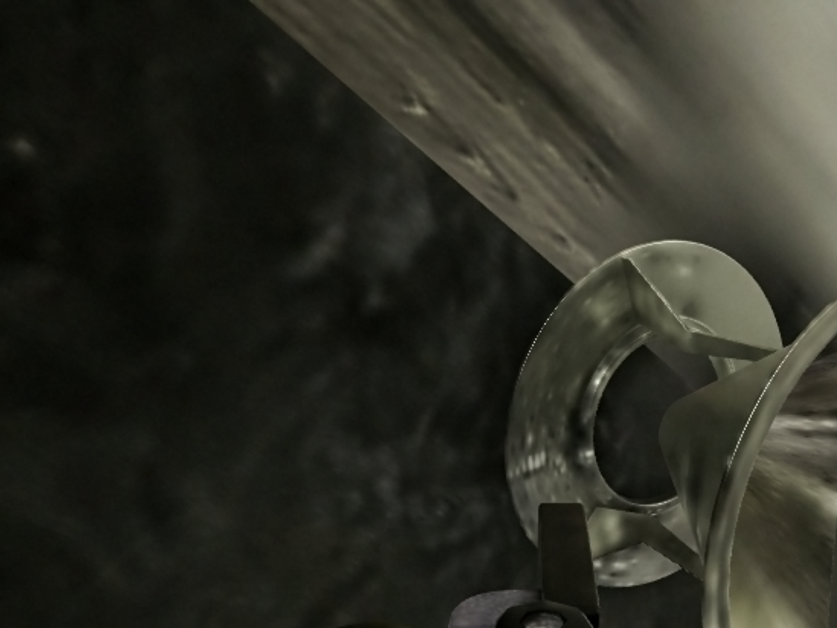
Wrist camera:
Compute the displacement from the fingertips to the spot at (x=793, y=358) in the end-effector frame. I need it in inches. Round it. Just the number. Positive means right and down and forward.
(+1, -1, +1)
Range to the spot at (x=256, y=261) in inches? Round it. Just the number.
8
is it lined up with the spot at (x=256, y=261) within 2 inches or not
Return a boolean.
False
